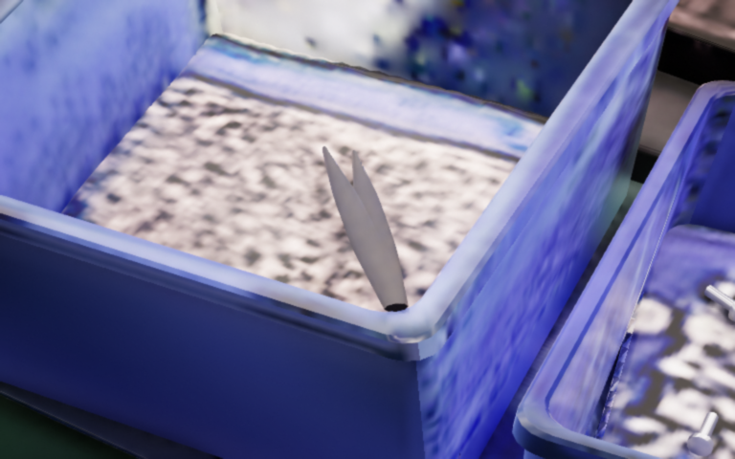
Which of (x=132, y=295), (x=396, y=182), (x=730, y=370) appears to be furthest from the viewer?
(x=396, y=182)

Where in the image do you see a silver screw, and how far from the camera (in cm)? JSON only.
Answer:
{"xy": [701, 440], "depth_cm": 56.1}

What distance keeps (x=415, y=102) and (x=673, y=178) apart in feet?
0.306

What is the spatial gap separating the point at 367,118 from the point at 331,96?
1.2 centimetres

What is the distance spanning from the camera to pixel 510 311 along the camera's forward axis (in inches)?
22.30

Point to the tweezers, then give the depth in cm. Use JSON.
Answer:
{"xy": [361, 222], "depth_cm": 57.2}

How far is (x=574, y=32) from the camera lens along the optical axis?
63.2 cm

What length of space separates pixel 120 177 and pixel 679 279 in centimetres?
12.7

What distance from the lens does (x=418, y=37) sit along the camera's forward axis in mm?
651

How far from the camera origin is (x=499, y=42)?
642 millimetres

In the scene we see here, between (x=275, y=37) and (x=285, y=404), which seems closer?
(x=285, y=404)

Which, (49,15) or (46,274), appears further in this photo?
(49,15)

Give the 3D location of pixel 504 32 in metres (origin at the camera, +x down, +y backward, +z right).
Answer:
(-0.045, -0.640, 0.031)

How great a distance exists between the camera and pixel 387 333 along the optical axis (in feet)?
1.690

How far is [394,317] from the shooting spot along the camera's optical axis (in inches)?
20.41

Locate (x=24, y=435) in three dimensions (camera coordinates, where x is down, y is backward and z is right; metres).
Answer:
(0.043, -0.586, -0.072)

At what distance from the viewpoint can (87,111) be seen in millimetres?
626

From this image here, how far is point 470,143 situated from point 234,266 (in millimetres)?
67

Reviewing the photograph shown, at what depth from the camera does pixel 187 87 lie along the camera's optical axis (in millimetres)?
656
